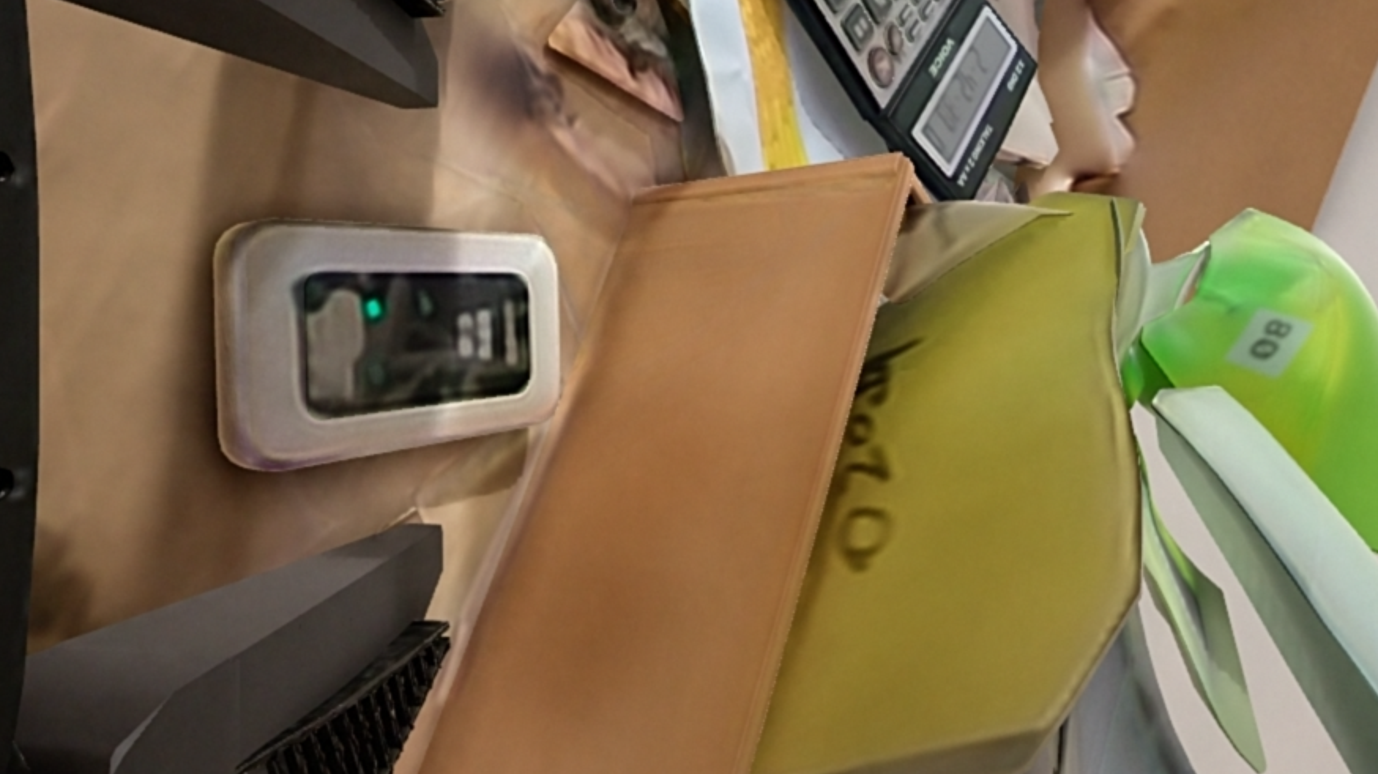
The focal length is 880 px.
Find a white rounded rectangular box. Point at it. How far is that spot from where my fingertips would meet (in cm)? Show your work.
Where the fingertips would meet: at (475, 315), depth ≈ 19.6 cm
White rounded rectangular box: at (478, 303), depth ≈ 25.9 cm
Ahead = object depth - fingertip depth = 25.9 - 19.6 = 6.3 cm
Right of the fingertips ≈ -2.1 cm
Down from the fingertips ≈ -0.4 cm
Total distance = √(ahead² + right² + down²) = √(6.3² + (-2.1)² + (-0.4)²) = 6.7 cm
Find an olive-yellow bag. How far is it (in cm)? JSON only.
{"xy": [915, 625], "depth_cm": 20.1}
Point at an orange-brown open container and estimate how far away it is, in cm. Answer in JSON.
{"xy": [645, 738], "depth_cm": 22.4}
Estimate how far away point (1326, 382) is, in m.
0.21
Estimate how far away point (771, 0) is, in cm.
38.4
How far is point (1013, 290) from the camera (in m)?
0.24
